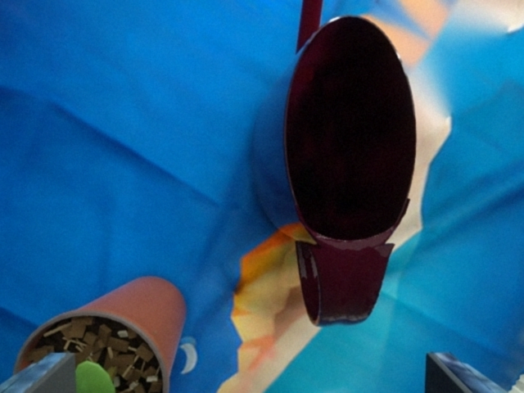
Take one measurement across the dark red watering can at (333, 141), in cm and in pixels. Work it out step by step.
Actual size ≈ 21.1 cm
Edge pixels: (310, 320), (351, 14)
Apparent size = √((351 − 310)² + (320 − 14)²) = 309 px
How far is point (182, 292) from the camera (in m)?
0.275
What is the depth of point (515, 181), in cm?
26.5
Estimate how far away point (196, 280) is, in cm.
27.4
